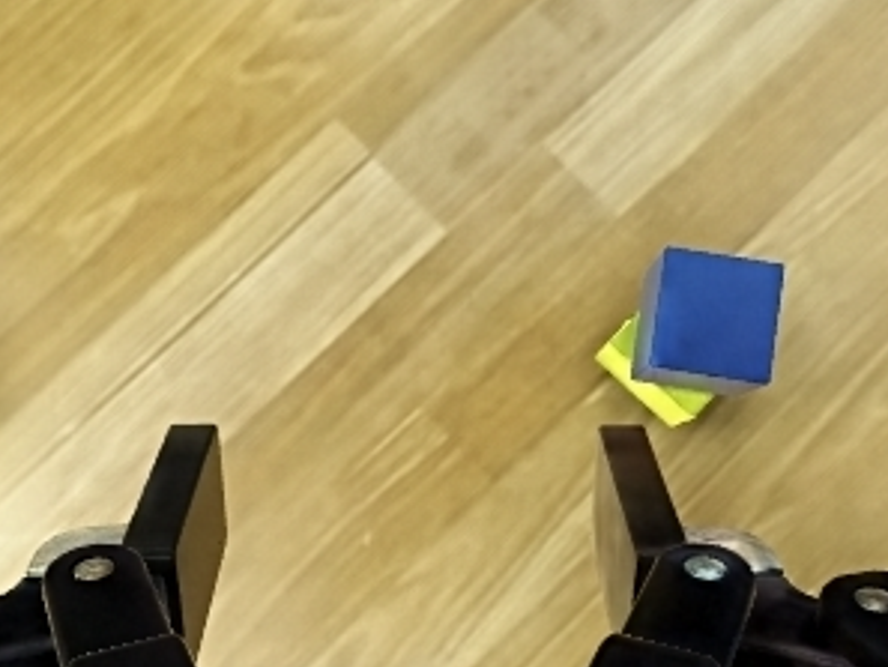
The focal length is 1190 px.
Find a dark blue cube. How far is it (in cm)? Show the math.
Pixel: (722, 339)
Edges: (639, 312), (776, 332)
Size in the image = √((776 − 639)² + (332 − 312)²) = 138 px
Physical size ≈ 2.9 cm
Depth = focal length × physical size ÷ size in the image = 1190 × 2.9 ÷ 138 = 25.0 cm
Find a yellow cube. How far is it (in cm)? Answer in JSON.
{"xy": [617, 351], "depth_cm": 26.8}
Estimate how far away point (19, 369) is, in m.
0.293
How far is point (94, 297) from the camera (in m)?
0.295
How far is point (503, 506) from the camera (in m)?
0.290
